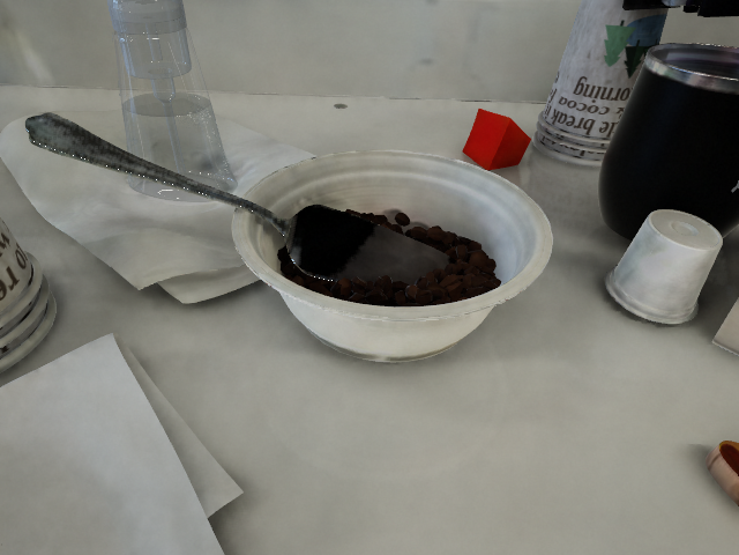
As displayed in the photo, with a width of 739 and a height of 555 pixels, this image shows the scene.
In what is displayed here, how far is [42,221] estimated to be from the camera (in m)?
0.347

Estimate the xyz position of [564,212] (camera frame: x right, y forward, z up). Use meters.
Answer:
(0.143, 0.378, 0.048)

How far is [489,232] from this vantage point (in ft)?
0.950

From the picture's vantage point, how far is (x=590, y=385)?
0.804 ft

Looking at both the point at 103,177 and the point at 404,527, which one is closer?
the point at 404,527

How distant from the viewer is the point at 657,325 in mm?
281

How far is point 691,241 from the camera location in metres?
0.260

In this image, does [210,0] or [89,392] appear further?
[210,0]

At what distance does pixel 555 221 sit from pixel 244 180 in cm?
22.8

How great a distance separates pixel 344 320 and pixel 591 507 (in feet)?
0.392

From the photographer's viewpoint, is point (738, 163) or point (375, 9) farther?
point (375, 9)

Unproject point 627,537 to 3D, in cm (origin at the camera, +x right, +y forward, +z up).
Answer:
(9.4, 18.8, -9.4)

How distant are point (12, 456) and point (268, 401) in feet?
0.324

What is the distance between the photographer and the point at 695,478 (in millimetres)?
208

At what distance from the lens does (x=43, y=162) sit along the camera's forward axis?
376mm

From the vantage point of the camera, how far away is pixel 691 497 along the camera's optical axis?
201mm

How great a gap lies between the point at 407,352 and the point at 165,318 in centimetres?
13.2
